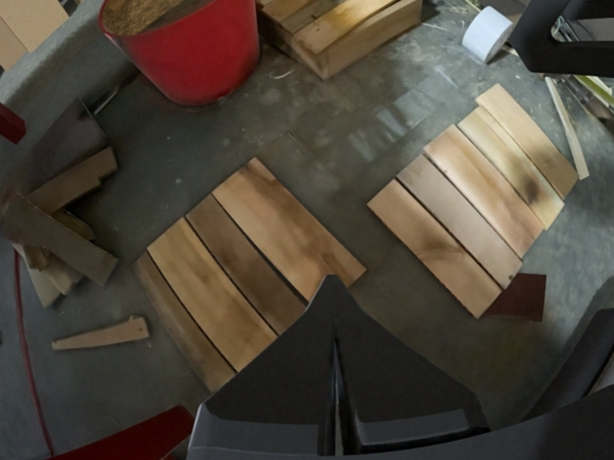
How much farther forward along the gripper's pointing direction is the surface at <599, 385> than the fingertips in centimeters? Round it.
Approximately 2 centimeters.
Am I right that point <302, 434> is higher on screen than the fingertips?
Nope.
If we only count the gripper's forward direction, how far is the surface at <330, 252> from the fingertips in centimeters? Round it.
Approximately 25 centimeters.
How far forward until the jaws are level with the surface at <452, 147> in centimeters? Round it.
Approximately 34 centimeters.
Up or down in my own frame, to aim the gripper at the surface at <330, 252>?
Down.
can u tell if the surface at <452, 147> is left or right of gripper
Right.
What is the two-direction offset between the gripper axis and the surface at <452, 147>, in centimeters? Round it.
19 centimeters to the right; 4 centimeters down.
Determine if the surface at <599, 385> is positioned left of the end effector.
Nope.
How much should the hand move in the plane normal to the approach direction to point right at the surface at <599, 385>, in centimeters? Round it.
30 centimeters to the right; 22 centimeters down.
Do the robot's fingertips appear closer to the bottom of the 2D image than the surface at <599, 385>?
Nope.
